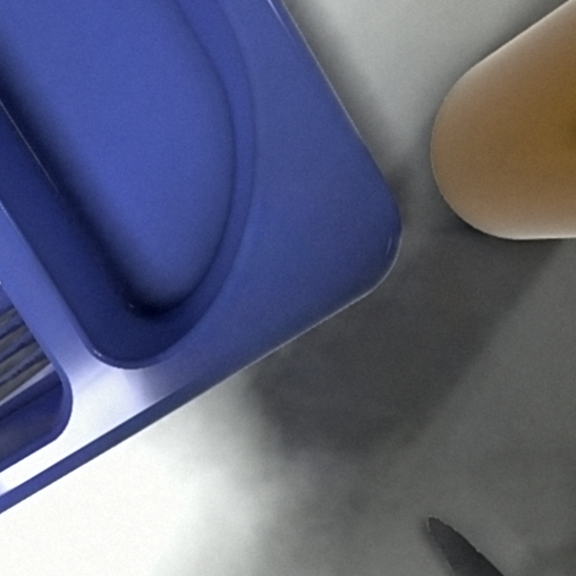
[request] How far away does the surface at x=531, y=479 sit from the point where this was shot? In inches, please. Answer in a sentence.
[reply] The camera is 8.8 in from the surface at x=531, y=479.
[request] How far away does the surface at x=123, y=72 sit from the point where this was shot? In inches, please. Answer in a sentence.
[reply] The camera is 7.7 in from the surface at x=123, y=72.
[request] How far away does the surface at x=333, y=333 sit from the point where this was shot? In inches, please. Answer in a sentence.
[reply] The camera is 8.3 in from the surface at x=333, y=333.
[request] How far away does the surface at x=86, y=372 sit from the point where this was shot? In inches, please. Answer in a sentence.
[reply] The camera is 6.1 in from the surface at x=86, y=372.
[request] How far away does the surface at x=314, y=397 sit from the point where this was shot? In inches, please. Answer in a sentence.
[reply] The camera is 8.3 in from the surface at x=314, y=397.
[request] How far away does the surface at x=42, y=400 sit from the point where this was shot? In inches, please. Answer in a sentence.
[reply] The camera is 7.4 in from the surface at x=42, y=400.
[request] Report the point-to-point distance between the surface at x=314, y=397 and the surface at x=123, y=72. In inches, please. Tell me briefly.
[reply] Around 4.9 in.
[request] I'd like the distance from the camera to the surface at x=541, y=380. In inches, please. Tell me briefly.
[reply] Estimated at 8.7 in.
